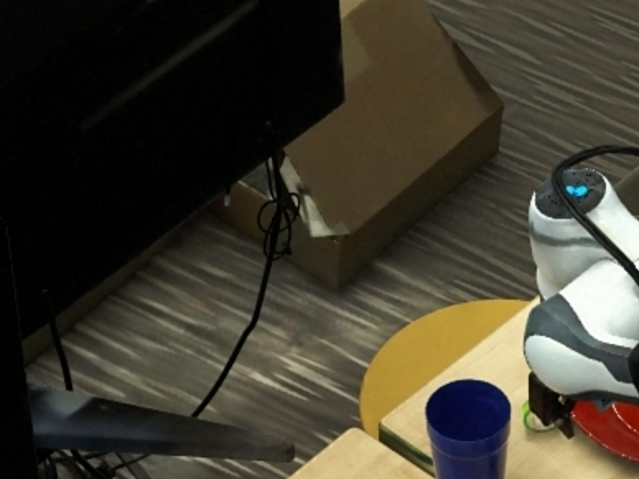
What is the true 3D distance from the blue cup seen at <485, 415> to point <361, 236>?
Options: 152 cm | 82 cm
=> 152 cm
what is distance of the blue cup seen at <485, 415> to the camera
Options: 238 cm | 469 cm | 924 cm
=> 469 cm
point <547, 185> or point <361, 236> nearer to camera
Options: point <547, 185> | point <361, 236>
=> point <547, 185>
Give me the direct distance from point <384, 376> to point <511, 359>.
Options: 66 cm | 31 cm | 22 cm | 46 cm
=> 46 cm
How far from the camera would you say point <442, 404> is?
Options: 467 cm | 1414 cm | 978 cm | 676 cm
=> 467 cm
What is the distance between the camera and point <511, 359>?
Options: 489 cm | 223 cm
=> 489 cm
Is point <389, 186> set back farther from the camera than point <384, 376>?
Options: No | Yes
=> Yes
